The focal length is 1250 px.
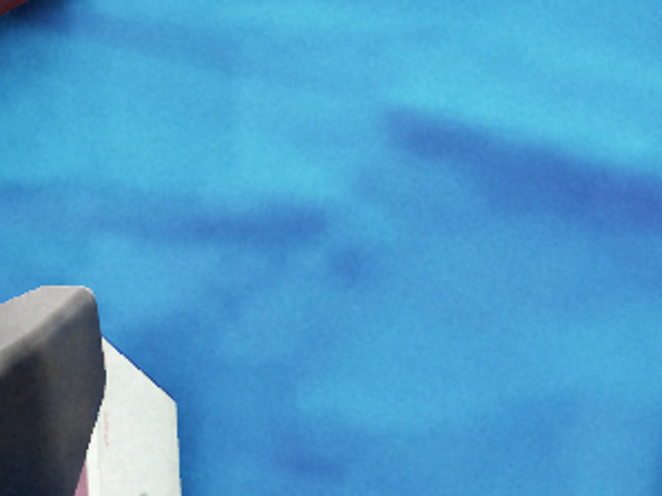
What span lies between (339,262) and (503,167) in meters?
0.048

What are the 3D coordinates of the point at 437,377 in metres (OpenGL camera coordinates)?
(0.026, -0.031, -0.299)

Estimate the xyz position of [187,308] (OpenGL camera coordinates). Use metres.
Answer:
(-0.035, -0.015, -0.313)

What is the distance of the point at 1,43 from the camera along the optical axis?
13.62 inches

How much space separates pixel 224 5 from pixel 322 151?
0.052 m

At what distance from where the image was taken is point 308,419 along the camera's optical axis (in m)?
0.299

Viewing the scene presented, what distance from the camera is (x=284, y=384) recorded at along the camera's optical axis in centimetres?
30.3

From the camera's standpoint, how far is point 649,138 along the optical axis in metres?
0.311

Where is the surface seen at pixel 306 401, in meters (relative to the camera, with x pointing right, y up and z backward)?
(-0.005, -0.037, -0.301)

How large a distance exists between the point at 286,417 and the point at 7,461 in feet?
0.683

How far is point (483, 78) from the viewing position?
323mm

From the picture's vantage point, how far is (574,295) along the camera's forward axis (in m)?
0.302

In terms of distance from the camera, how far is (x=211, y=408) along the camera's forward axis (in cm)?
30.4

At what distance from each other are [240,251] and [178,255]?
0.051 ft

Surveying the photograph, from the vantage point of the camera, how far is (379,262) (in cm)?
31.1

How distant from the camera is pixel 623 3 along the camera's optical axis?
327 millimetres
